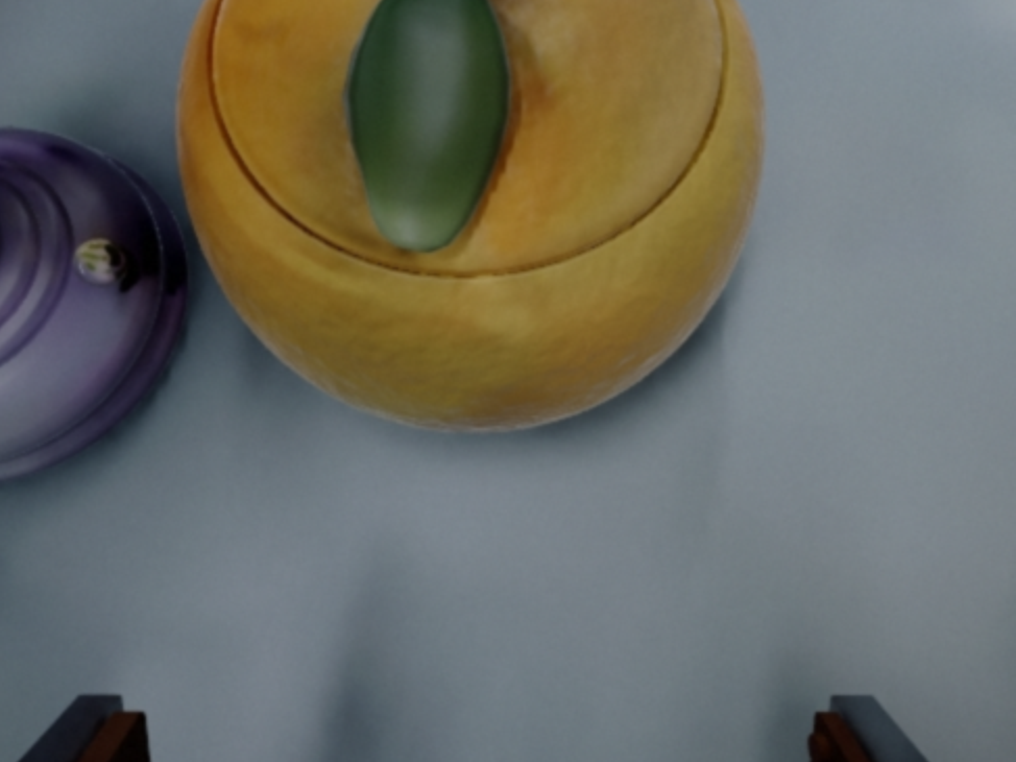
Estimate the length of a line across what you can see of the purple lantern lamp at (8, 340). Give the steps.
True size ≈ 7.1 cm
Endpoints: (8, 127), (8, 482)
Size in the image = 482 − 127 = 355 px
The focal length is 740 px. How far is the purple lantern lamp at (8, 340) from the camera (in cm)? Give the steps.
Depth = focal length × true size ÷ size in the image = 740 × 7.1 ÷ 355 = 14.8 cm
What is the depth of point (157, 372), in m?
0.150
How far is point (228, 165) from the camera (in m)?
0.099
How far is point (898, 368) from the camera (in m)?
0.153
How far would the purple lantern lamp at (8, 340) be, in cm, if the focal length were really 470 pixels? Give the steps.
Depth = focal length × true size ÷ size in the image = 470 × 7.1 ÷ 355 = 9.4 cm
